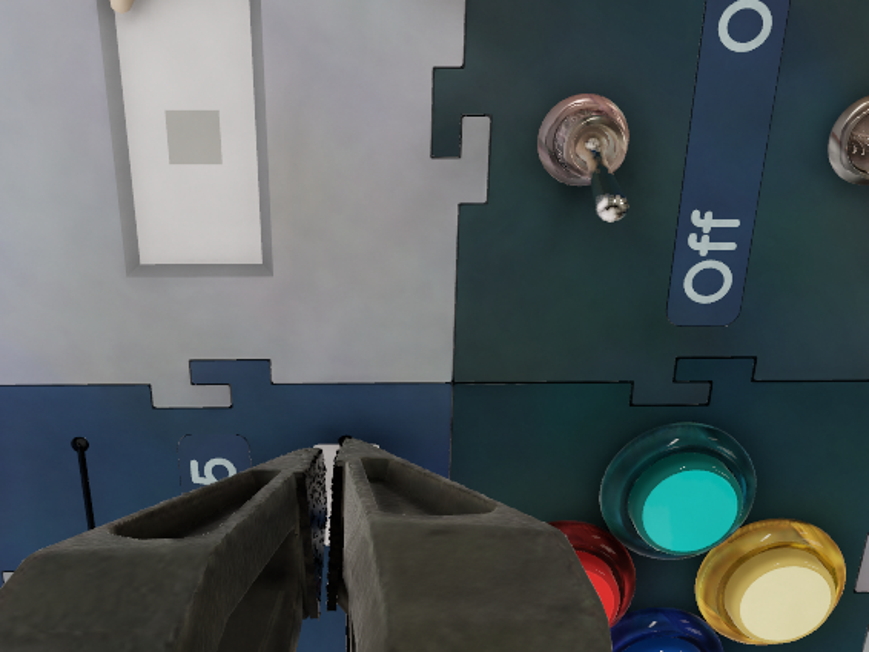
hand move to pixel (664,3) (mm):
59 to the right / 80 up / 34 forward
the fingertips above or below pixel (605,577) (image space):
above
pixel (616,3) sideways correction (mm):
50 to the right
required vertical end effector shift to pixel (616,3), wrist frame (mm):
80 up
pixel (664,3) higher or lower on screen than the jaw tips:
higher
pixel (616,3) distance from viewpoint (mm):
145
